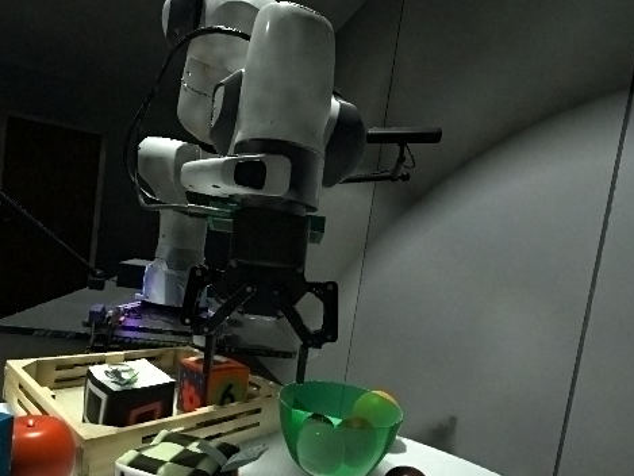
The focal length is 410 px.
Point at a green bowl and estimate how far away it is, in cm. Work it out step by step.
Location: (364, 453)
Opposite edges: (280, 421), (392, 443)
Size in the image = sqrt((392 - 280)^2 + (443 - 421)^2) = 114 px
Actual size: about 12.9 cm
Distance = focal length * actual size / size in the image = 410 * 12.9 / 114 = 46.4 cm
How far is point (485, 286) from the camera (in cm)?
143.5
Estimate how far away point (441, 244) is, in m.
1.669
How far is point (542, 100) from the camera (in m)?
1.299
